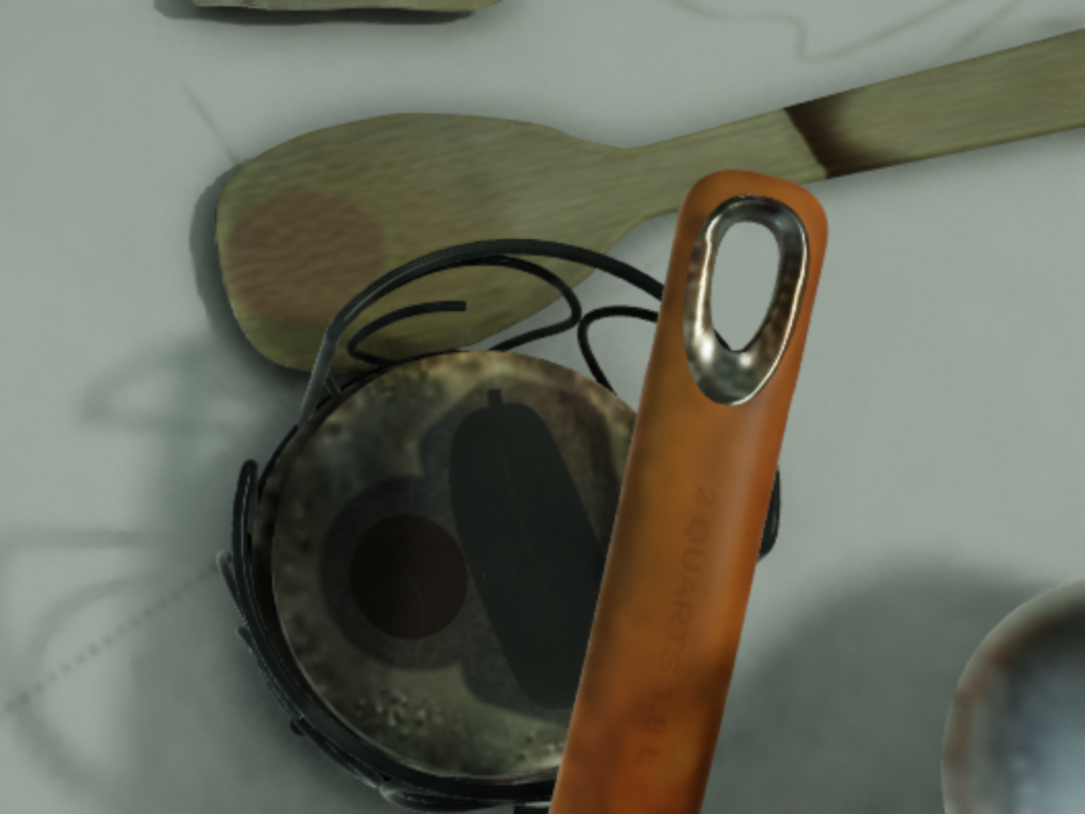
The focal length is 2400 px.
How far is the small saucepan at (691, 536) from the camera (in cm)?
44.1
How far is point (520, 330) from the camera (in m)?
0.60
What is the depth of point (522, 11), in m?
0.62
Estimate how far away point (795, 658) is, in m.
0.59
